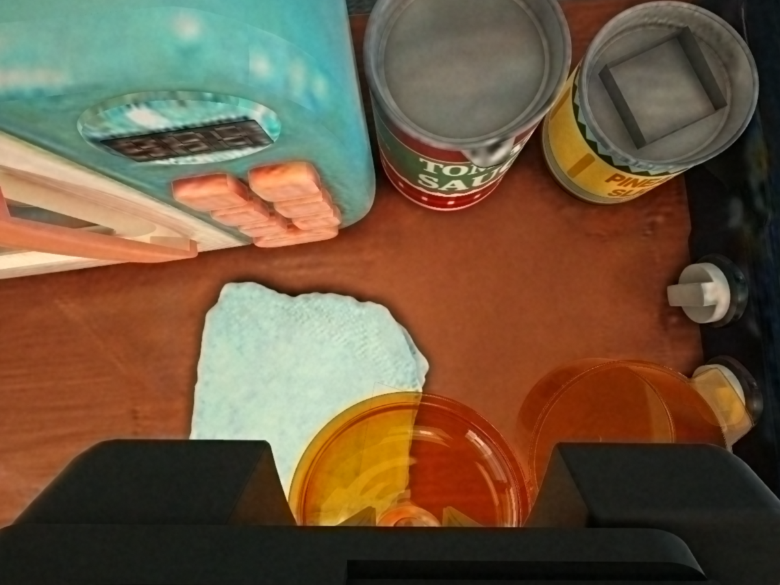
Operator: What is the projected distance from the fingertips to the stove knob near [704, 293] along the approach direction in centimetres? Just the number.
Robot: 7.7
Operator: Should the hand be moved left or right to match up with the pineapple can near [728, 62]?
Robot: right
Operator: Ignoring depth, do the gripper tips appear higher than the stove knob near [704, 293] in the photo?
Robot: No
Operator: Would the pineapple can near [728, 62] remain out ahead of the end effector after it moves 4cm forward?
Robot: Yes
